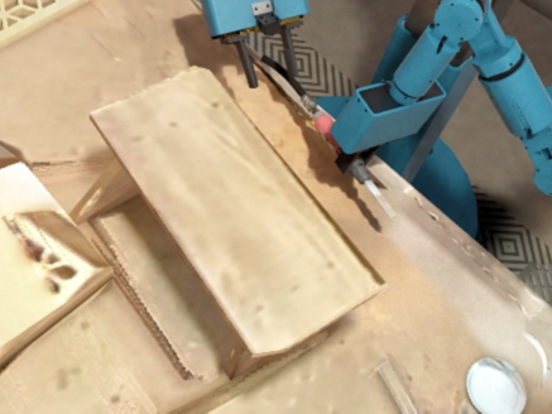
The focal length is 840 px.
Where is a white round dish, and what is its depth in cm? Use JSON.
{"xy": [502, 380], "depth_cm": 117.9}
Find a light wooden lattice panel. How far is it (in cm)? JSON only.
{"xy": [46, 14], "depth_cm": 133.8}
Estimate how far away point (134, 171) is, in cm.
101.5
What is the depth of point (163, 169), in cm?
102.5
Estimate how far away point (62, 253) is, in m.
1.075
